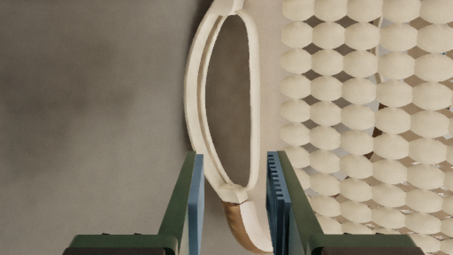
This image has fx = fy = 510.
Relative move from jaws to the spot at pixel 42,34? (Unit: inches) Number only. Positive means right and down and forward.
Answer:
[-2.9, -2.2, 0.2]
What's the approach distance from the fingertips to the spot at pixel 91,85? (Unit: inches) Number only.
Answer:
1.0
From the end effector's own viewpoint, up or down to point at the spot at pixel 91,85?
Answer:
up
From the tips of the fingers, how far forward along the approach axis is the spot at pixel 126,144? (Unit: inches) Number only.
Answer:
1.8
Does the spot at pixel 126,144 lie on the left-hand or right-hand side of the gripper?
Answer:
left
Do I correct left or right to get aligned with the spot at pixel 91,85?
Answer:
left
